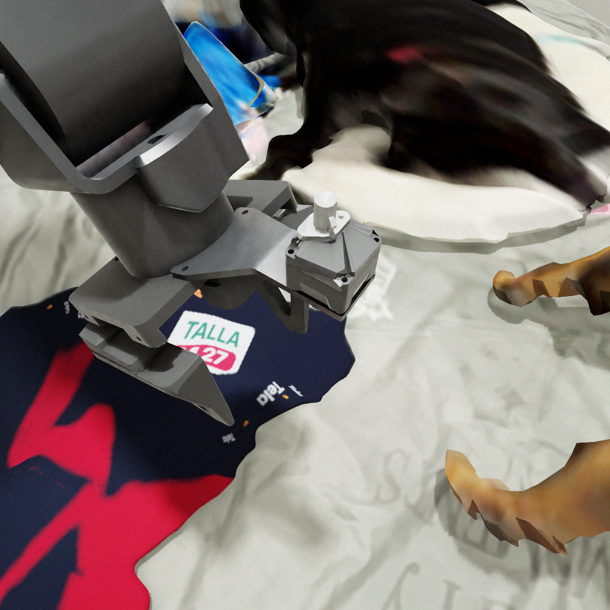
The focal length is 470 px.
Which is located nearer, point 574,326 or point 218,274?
point 218,274

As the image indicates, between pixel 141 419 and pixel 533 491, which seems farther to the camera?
pixel 141 419

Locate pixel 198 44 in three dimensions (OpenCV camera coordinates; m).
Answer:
(-0.148, -0.360, 0.658)

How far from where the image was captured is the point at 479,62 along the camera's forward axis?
0.63m

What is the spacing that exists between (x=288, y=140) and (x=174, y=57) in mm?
461

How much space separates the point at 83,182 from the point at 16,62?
1.48 inches

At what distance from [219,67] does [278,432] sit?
1.729 ft

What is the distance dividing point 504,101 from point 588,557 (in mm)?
521

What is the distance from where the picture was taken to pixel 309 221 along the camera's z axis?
0.16 m

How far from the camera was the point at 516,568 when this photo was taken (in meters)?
0.41

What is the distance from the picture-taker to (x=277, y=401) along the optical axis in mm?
463

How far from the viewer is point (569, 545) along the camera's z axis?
0.43m

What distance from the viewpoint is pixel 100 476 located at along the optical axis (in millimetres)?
412

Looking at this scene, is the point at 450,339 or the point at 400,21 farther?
the point at 400,21

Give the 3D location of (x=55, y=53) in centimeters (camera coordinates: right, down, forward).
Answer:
(-7.7, -7.7, 14.6)

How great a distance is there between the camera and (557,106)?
0.64 metres

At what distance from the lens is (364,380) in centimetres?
48.5
